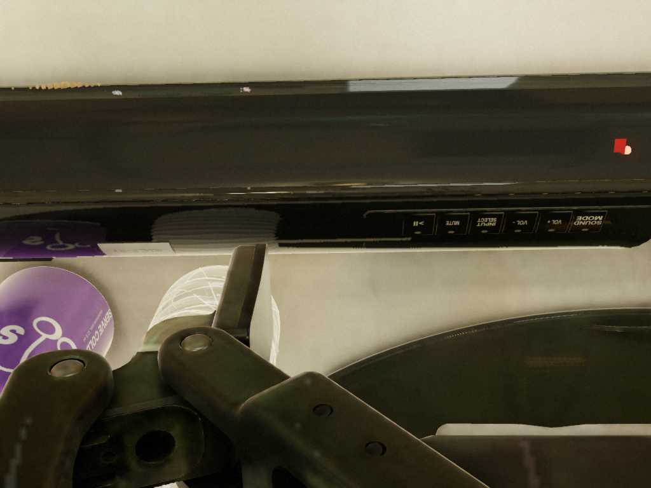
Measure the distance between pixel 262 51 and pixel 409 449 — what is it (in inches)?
11.21

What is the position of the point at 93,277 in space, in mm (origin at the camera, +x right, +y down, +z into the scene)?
(-123, 18, 389)

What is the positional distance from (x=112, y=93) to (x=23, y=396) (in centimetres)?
23.1

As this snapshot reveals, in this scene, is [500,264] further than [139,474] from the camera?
Yes

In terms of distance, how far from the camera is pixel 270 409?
3.55 inches

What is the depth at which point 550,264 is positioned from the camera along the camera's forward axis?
1.255ft

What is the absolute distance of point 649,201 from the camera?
279mm

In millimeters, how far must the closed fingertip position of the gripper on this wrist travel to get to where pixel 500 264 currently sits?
222

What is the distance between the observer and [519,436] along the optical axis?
9.5 centimetres

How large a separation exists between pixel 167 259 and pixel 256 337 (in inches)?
10.41

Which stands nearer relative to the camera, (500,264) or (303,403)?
(303,403)

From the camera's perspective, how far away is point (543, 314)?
390 mm

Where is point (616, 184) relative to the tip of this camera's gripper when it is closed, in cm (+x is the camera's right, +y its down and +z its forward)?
(7.9, -2.6, 10.8)

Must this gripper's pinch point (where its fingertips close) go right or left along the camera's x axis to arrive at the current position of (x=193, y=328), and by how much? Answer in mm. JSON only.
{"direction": "left", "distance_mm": 52}

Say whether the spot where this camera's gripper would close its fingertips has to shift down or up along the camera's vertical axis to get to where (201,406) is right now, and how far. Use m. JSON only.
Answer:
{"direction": "down", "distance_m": 0.019}

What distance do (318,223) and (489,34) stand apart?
128 millimetres

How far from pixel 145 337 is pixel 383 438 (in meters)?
0.055

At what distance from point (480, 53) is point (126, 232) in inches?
7.07

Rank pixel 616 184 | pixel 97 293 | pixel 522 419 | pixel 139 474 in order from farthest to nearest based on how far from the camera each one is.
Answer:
1. pixel 522 419
2. pixel 97 293
3. pixel 616 184
4. pixel 139 474

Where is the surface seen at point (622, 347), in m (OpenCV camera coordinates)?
(0.159, 0.055, 0.392)

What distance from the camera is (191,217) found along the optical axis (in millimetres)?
286

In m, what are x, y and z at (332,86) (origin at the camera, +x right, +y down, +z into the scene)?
(0.003, -0.066, 0.308)

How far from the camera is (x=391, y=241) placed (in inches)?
11.78

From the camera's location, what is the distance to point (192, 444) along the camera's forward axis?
11.2 centimetres

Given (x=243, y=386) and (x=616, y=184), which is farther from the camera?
(x=616, y=184)

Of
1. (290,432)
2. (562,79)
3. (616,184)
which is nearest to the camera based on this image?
(290,432)

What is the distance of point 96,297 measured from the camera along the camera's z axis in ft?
1.235
